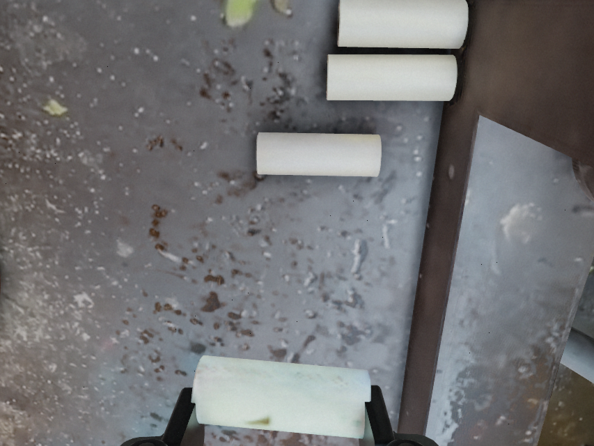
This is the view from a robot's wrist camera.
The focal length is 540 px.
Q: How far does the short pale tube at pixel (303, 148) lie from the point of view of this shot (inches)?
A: ~10.8in
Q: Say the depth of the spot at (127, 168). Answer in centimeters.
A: ~30.3cm
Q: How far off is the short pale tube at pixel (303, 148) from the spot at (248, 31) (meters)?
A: ~0.066m
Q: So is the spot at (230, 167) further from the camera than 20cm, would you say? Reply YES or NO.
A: YES
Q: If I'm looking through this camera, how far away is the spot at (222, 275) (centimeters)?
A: ~32.8cm
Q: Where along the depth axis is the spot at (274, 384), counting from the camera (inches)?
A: ~6.8in
